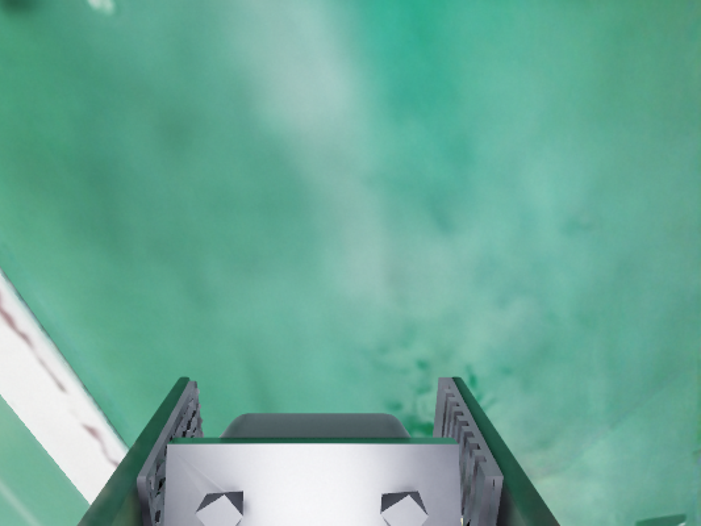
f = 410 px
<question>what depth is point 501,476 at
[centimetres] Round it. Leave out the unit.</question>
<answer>9</answer>
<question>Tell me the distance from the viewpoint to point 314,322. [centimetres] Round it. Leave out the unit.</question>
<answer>19</answer>
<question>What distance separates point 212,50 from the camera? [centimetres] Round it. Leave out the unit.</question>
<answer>14</answer>
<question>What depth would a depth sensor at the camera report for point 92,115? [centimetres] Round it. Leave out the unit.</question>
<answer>15</answer>
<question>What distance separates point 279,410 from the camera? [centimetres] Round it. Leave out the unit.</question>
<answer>21</answer>
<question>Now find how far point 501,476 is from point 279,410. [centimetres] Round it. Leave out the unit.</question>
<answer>14</answer>
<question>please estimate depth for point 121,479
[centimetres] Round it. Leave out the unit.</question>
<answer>9</answer>
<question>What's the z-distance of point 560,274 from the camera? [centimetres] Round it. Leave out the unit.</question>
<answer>19</answer>
